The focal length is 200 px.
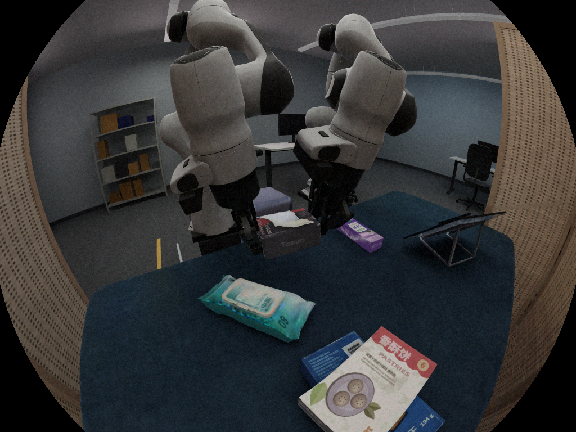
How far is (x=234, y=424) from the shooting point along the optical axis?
0.17 metres

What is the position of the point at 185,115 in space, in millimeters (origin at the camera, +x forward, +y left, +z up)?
(194, 118, 115)

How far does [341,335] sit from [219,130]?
1.215 feet

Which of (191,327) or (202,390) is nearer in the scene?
(202,390)

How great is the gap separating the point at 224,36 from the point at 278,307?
1.731ft

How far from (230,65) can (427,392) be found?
52.9 cm

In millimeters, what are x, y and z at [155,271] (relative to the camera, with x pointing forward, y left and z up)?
(457, 358, -150)

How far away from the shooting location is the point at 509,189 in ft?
1.69

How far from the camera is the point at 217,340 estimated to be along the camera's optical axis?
30.2 cm

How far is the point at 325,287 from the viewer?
0.42 m

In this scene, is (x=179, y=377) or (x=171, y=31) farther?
(x=171, y=31)

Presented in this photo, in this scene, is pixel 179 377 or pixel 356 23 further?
pixel 356 23

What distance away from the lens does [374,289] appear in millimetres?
408

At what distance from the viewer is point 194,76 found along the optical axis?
0.16 meters

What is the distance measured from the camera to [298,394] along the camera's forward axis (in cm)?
21.7

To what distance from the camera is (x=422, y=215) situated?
74.2cm

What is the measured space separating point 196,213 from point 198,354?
42.7 cm
